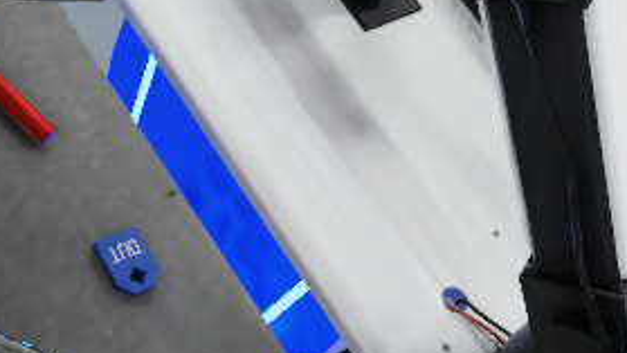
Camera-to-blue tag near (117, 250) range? 30.3 inches
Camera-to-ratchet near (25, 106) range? 31.0 inches
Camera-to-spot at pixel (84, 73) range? 32.8 inches
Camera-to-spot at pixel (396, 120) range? 35.8 inches
